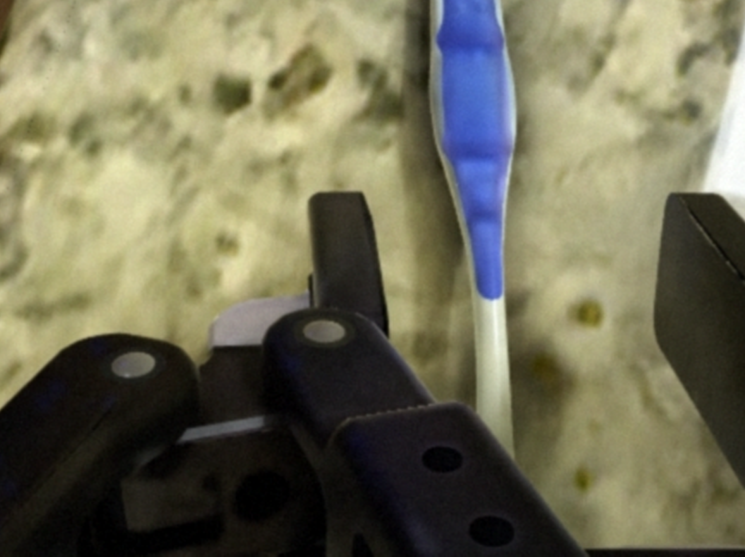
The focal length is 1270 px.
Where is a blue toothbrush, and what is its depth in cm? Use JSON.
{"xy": [460, 76], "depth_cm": 19.4}
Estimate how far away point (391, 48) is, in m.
0.206
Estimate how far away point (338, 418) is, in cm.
10.8
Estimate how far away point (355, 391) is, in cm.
11.2
